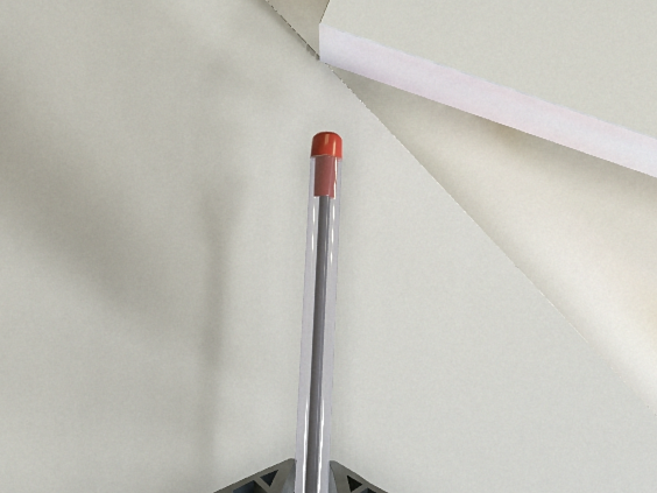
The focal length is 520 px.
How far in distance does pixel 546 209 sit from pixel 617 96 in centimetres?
4.1

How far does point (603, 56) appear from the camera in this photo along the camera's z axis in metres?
0.114

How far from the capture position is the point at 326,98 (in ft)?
0.430

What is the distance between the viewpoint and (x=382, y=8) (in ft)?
0.377

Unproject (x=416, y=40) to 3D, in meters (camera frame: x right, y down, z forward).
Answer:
(0.020, -0.046, 0.114)

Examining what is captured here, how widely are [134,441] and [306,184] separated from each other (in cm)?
7.1

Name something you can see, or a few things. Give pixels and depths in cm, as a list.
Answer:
- clear pen [312,456]: 10.2 cm

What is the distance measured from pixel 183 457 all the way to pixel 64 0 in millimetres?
119

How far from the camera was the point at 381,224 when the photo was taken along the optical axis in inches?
5.01

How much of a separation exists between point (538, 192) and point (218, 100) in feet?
0.301

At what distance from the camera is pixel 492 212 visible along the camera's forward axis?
0.479ft

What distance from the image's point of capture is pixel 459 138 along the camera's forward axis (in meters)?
0.149

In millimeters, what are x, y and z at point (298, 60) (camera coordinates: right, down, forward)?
(-8, -48, 132)

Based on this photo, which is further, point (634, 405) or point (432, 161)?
point (432, 161)

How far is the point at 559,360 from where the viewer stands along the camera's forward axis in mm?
123

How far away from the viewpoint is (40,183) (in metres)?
0.128
